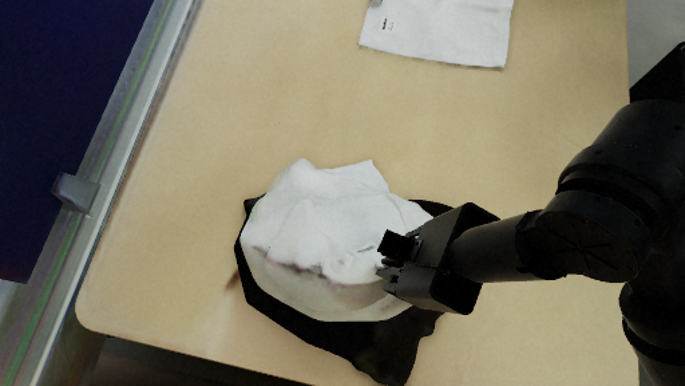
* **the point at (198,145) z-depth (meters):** 0.814
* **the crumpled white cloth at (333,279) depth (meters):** 0.592
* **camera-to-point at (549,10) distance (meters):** 0.912
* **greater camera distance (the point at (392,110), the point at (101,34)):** point at (392,110)
